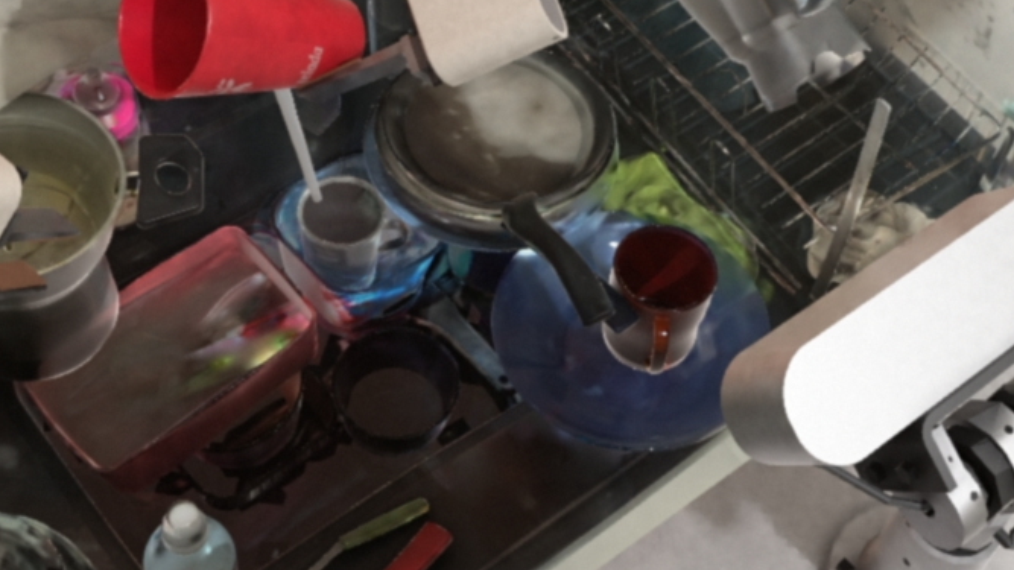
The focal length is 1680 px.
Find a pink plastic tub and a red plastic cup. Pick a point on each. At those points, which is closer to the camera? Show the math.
Pink plastic tub: pixel (164, 412), depth ≈ 139.4 cm
Red plastic cup: pixel (187, 17), depth ≈ 110.4 cm
Comparison: 110.4 < 139.4
Closer to the camera: red plastic cup
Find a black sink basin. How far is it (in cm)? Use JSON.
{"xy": [8, 399], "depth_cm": 137.6}
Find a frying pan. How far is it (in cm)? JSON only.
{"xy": [514, 113], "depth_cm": 150.8}
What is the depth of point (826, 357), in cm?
55.1
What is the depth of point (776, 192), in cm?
160.7
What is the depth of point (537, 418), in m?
1.424
